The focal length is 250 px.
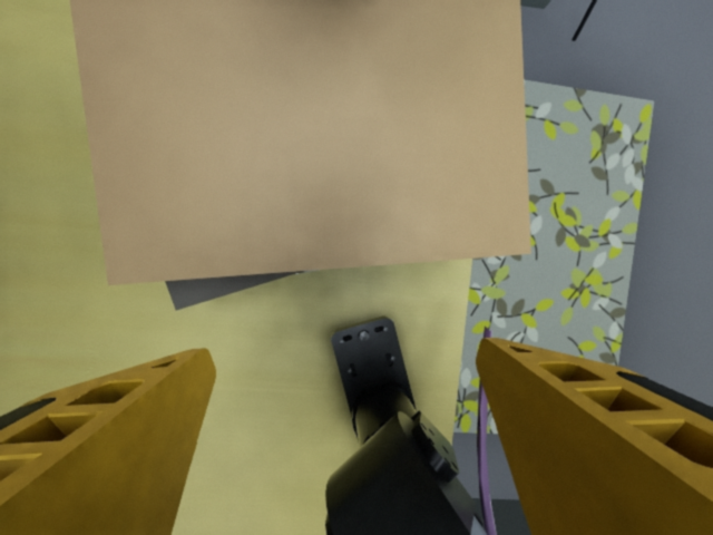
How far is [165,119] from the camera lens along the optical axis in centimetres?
14.6

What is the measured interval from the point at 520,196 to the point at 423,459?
0.17 metres

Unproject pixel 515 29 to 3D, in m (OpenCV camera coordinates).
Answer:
(0.101, -0.151, 0.160)

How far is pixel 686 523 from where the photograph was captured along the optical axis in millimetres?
35

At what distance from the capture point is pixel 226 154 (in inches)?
5.87

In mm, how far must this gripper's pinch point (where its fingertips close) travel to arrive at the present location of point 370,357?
189

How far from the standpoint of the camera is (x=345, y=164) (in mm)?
155

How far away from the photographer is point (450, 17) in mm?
156

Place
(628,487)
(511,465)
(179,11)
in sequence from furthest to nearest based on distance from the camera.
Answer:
(179,11), (511,465), (628,487)

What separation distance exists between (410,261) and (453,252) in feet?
0.10

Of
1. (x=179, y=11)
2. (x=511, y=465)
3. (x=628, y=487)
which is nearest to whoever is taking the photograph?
(x=628, y=487)

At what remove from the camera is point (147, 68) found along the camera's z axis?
0.14 meters

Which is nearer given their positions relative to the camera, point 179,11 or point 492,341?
point 492,341

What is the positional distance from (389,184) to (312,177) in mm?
48

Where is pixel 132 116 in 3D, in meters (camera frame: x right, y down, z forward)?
(-0.128, -0.086, 0.144)

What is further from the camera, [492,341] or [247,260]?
[247,260]

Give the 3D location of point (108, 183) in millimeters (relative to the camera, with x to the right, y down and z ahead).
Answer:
(-142, -48, 145)

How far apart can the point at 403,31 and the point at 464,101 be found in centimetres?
5.6

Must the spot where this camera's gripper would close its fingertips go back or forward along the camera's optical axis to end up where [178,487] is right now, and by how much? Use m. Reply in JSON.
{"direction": "back", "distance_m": 0.022}

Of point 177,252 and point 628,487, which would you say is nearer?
point 628,487

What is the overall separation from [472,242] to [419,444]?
0.439ft

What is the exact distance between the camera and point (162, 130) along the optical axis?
0.478 ft

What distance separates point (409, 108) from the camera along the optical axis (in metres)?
0.16

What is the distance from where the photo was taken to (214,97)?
14.7 cm

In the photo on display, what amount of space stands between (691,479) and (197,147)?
20.6cm

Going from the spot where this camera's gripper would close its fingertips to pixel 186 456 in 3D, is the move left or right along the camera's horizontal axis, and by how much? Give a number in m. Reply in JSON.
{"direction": "left", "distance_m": 0.047}

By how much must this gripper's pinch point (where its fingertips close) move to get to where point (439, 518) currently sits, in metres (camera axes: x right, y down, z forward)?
(0.046, 0.099, 0.038)
